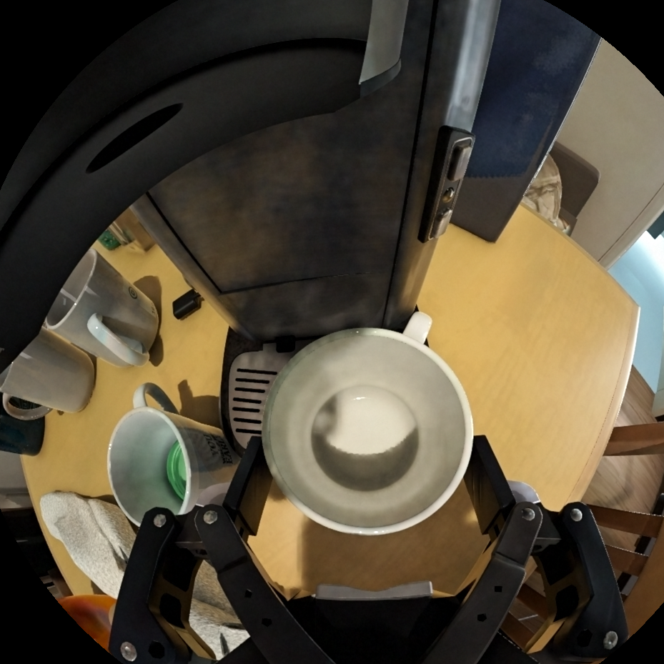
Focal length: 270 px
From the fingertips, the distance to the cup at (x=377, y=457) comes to 6 cm.
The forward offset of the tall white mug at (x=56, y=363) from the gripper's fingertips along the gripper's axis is 4 cm.
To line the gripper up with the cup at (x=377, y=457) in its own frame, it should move 1 cm to the right and 5 cm down.
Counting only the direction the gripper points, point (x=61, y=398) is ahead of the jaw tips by 3 cm.
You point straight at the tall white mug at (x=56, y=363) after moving 33 cm to the left and 1 cm up.
